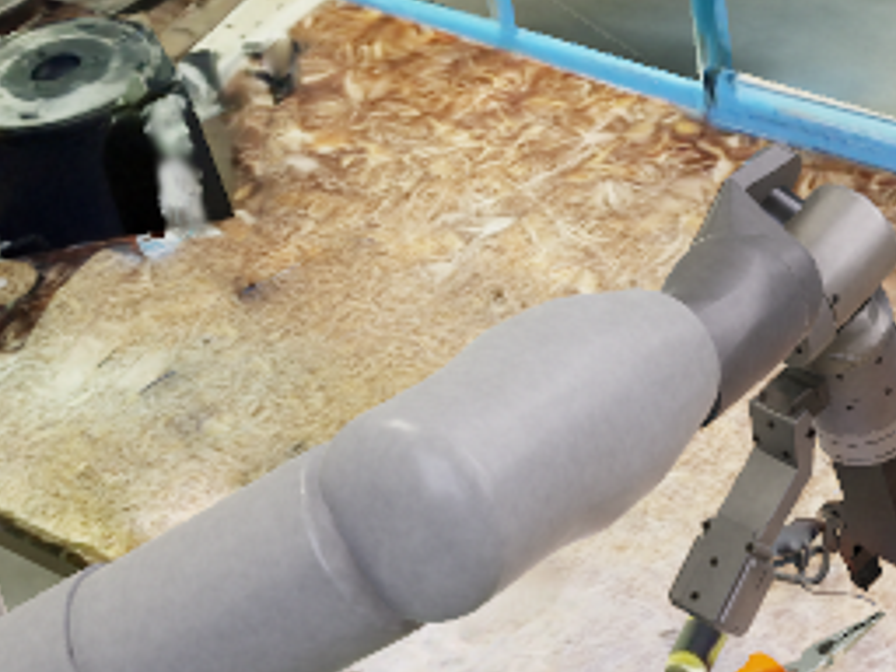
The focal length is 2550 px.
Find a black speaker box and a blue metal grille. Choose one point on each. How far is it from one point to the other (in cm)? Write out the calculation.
Black speaker box: pixel (96, 120), depth ~ 187.2 cm
Blue metal grille: pixel (792, 120), depth ~ 194.4 cm
Offset in the image plane ~ 51.1 cm
Depth offset = 194.4 - 187.2 = 7.2 cm
Total distance = sqrt(offset in the image plane**2 + depth offset**2) = sqrt(51.1**2 + 7.2**2) = 51.6 cm
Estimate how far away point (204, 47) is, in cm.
209.0
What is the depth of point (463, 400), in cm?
98.1
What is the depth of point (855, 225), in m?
1.25
